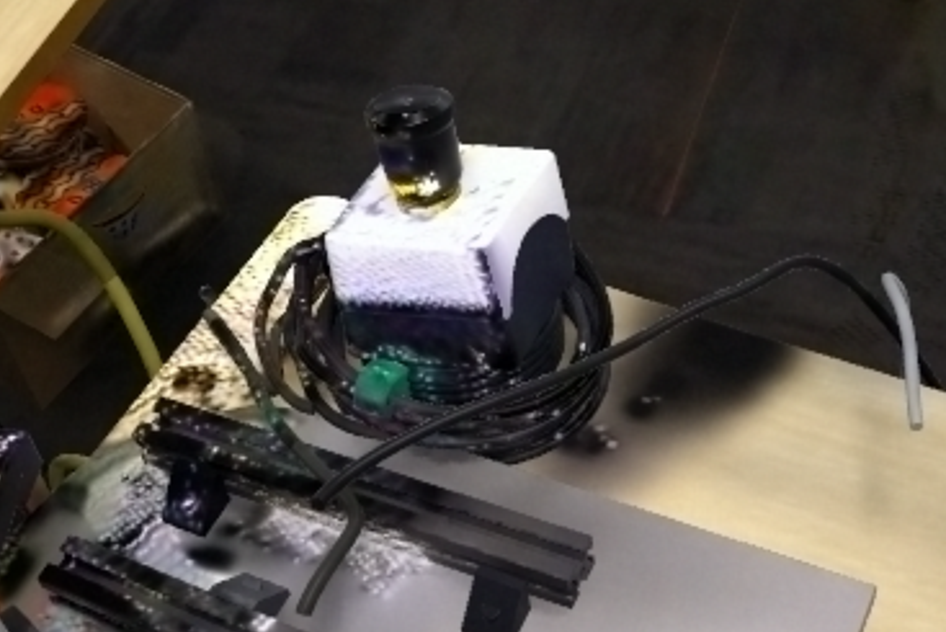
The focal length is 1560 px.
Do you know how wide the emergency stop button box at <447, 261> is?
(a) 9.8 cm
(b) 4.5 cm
a

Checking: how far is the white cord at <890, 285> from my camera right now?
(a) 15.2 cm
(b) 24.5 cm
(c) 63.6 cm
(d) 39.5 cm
c

